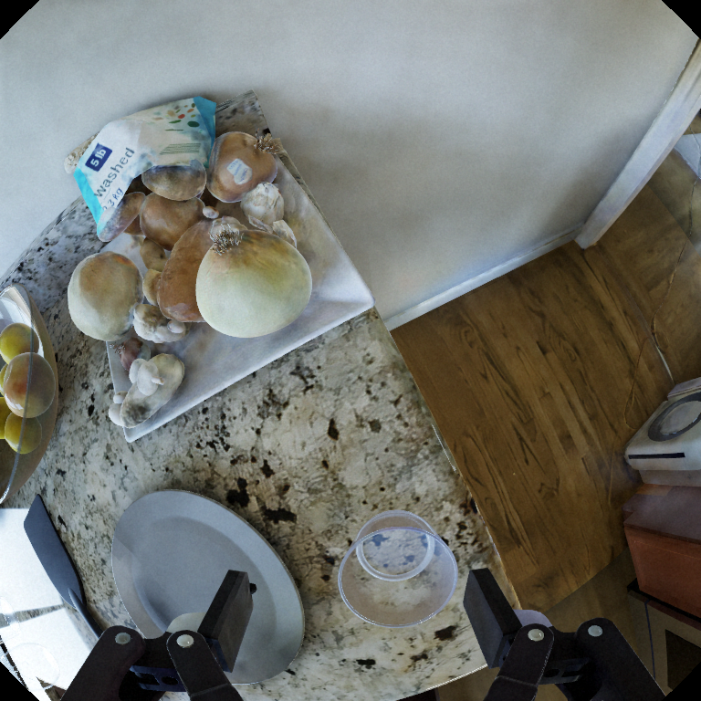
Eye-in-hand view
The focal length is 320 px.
Query: How far is the clear tumbler at (x=382, y=570) from me, looking through this camera?
Result: Roughly 223 mm from the viewpoint.
Query: How far away does the point at (x=565, y=167) sit from the point where this was shot?
Result: It's 688 mm away.
Query: Distance, the garlic bulb at (x=159, y=331) to the brown onion at (x=248, y=156)?
Result: I'd say 192 mm.
Query: Tell me the distance from the viewpoint to the brown onion at (x=248, y=156).
Result: Around 271 mm.
Query: Find the real distance, not the image one, between the point at (x=187, y=277) and the point at (x=565, y=167).
Result: About 1000 mm.
Query: How far is the point at (x=494, y=24) from me, looking through this camera?
Result: 261 mm or so.
